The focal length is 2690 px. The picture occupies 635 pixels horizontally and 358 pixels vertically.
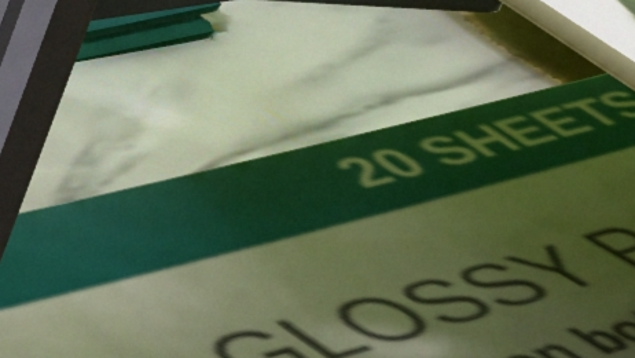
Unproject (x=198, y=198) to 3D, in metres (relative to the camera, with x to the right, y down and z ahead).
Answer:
(-0.018, 0.003, 0.401)

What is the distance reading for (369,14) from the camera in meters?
0.683

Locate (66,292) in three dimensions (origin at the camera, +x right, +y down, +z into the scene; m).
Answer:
(-0.034, 0.016, 0.372)

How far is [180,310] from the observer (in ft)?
1.216

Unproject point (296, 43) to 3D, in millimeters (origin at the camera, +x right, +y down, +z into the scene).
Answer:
(-5, -33, 660)

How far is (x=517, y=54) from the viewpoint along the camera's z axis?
0.656 m

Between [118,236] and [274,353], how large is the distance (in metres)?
0.038

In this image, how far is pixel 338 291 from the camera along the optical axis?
380mm

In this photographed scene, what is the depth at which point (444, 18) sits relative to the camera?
681 millimetres

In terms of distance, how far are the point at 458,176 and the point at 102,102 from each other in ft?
0.706

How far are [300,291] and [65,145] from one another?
8.73 inches

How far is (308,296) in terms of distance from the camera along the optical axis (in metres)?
0.377

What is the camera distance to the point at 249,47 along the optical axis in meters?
0.657

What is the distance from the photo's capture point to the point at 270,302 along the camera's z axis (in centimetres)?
37.5

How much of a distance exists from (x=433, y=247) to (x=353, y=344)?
0.034 meters

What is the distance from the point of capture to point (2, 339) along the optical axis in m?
0.359
